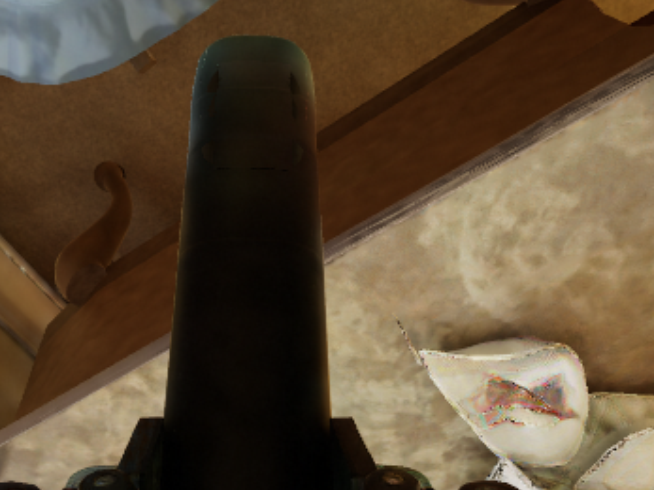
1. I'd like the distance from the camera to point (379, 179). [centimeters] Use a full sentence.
Seen from the camera, point (379, 179) lies at a depth of 51.4 cm.
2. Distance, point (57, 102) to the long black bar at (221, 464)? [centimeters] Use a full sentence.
From point (57, 102) to the long black bar at (221, 464) it is 83.1 cm.
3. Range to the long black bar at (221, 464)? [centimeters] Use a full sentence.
The long black bar at (221, 464) lies at roughly 15.4 cm from the camera.
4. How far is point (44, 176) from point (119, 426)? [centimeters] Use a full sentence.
From point (44, 176) to point (119, 426) it is 60.1 cm.
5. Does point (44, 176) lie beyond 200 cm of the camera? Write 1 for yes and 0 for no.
0
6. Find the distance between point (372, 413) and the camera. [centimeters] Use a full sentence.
Relative to the camera, point (372, 413) sits at a depth of 45.5 cm.
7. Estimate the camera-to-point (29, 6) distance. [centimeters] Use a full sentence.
From the lens, point (29, 6) is about 39.2 cm away.
